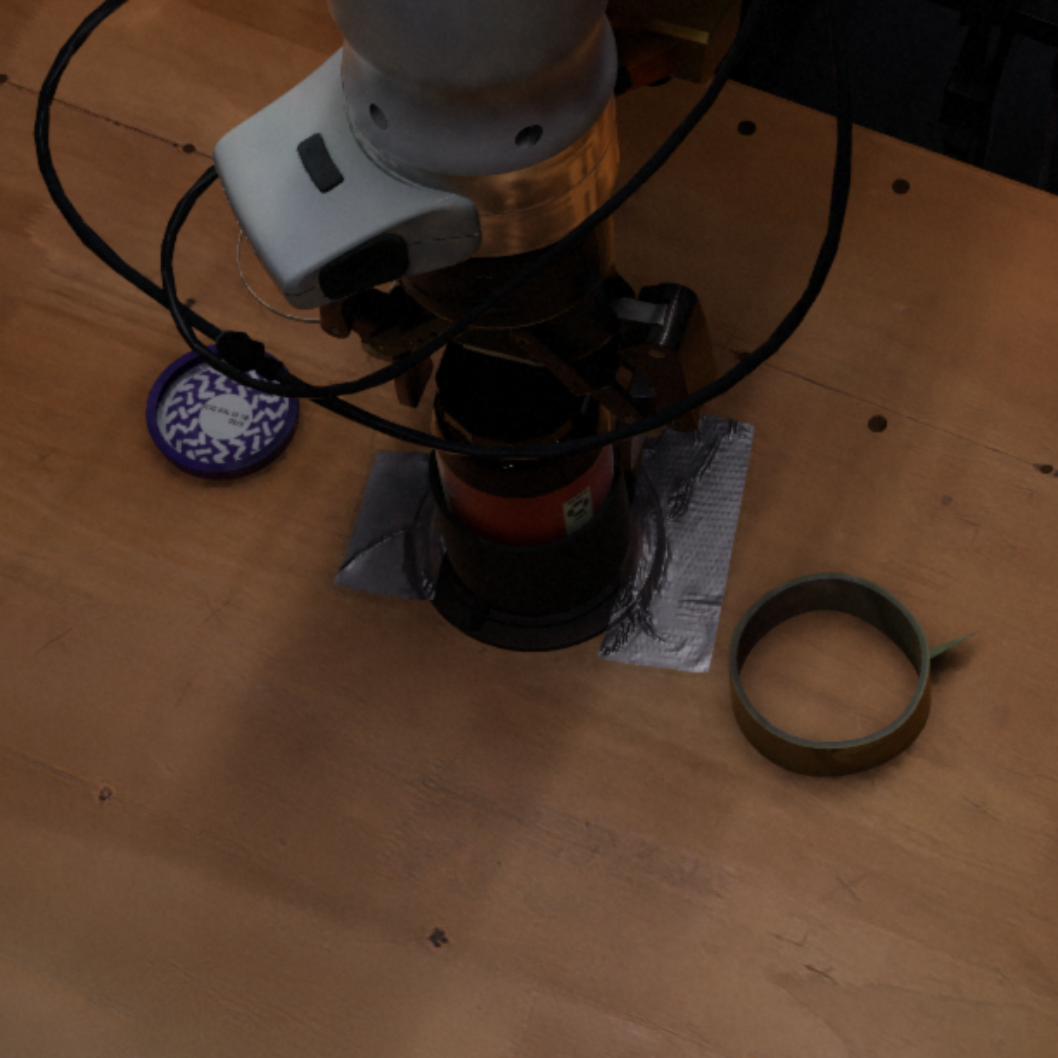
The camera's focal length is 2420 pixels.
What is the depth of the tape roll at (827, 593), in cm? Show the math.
Physical size: about 8.9 cm
Opposite edges: (734, 628), (925, 724)
Size in pixels = sqrt((925 - 734)^2 + (724 - 628)^2) = 214 px
Distance = focal length * physical size / size in pixels = 2420 * 8.9 / 214 = 100.6 cm
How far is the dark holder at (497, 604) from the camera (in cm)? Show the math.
Physical size: about 7.8 cm
Opposite edges: (446, 547), (628, 547)
Size in pixels = 628 - 446 = 182 px
Distance = focal length * physical size / size in pixels = 2420 * 7.8 / 182 = 103.7 cm
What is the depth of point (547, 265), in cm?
78.0
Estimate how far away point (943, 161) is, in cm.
115.0
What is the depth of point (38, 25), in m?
1.17
